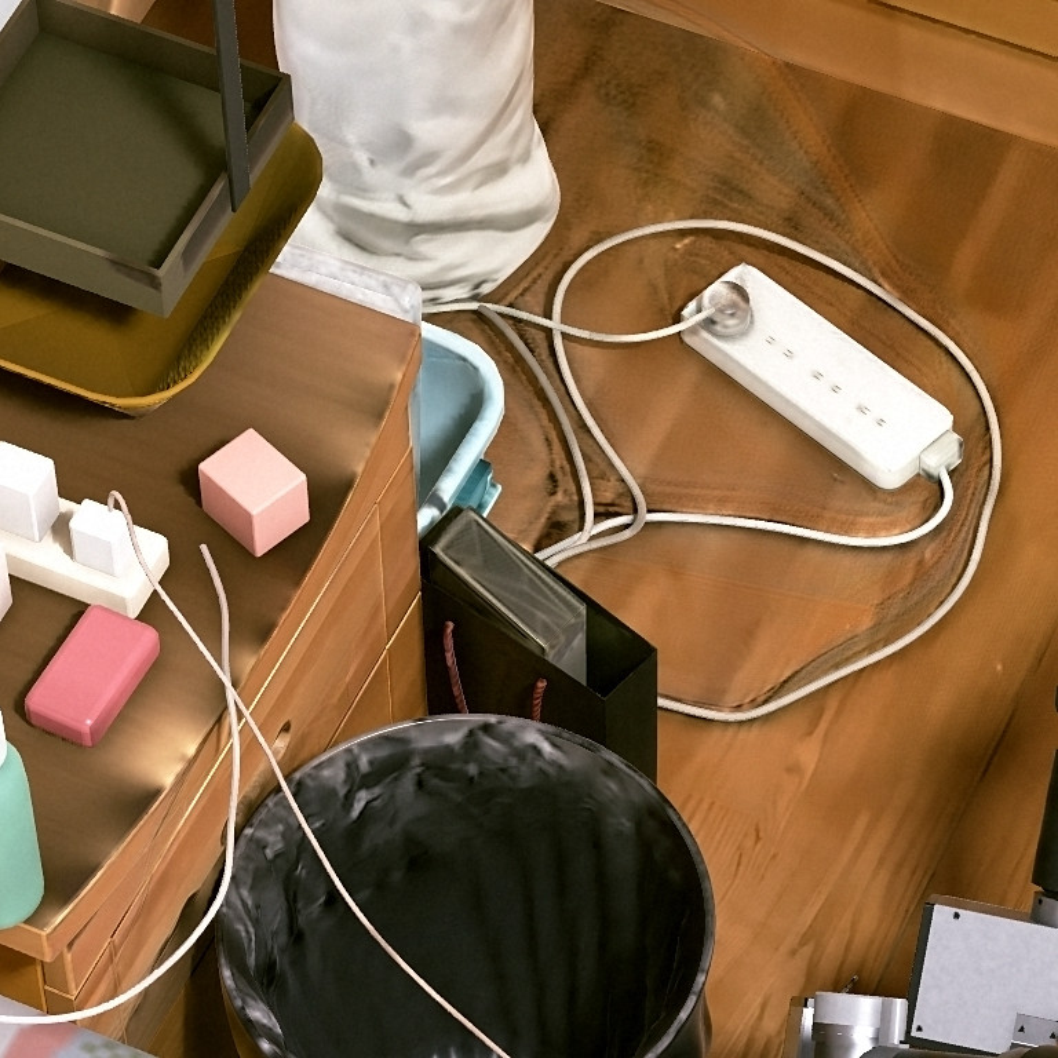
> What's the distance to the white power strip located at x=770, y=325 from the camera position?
~3.80 meters
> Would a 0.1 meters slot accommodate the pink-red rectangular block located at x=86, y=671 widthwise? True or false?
true
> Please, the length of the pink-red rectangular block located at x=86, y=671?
~0.08 meters
